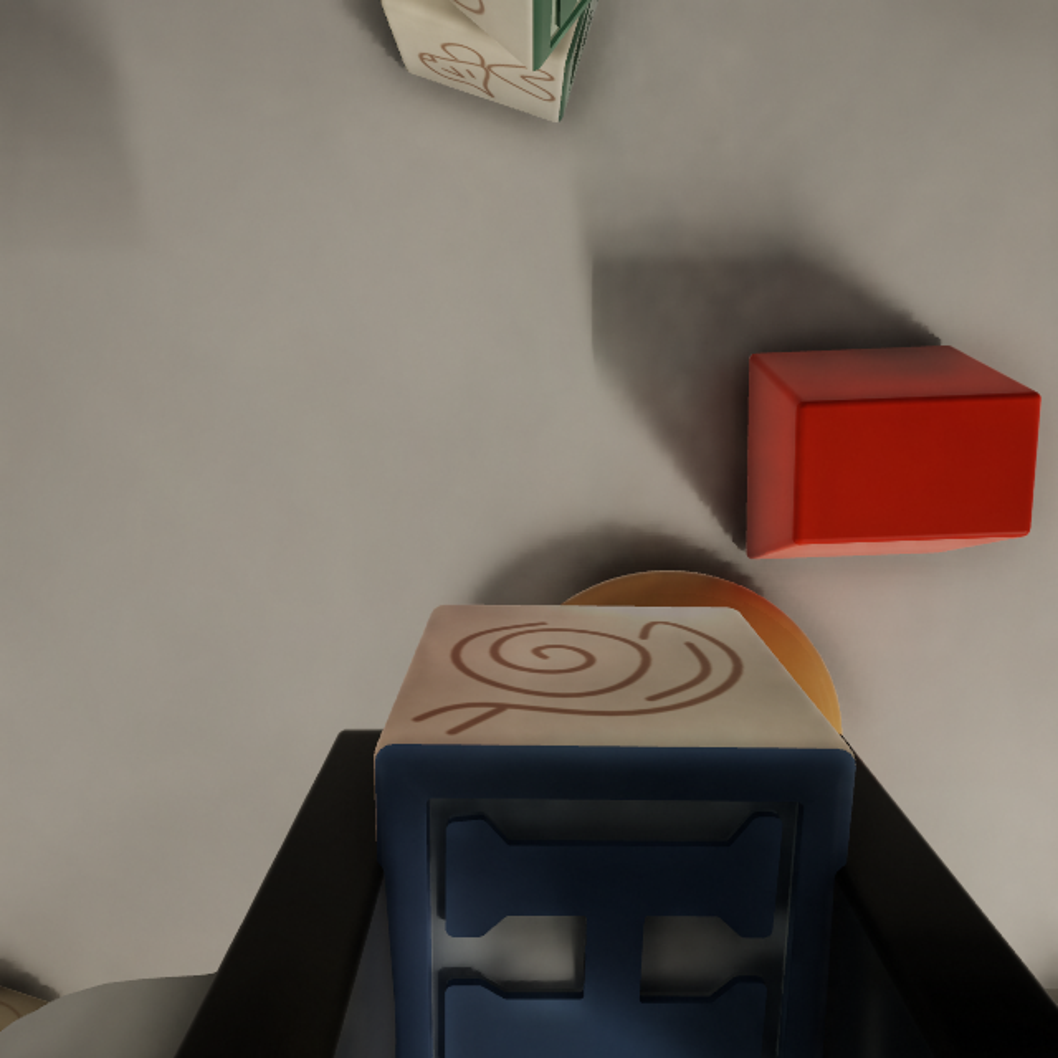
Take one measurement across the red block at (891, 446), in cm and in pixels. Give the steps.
Actual size ~ 4.0 cm
Opposite edges: (888, 347), (896, 553)
Apparent size = sqrt((896 - 888)**2 + (553 - 347)**2) = 206 px
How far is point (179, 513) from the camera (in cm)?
17.1
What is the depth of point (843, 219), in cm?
16.1
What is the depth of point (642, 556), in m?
0.172
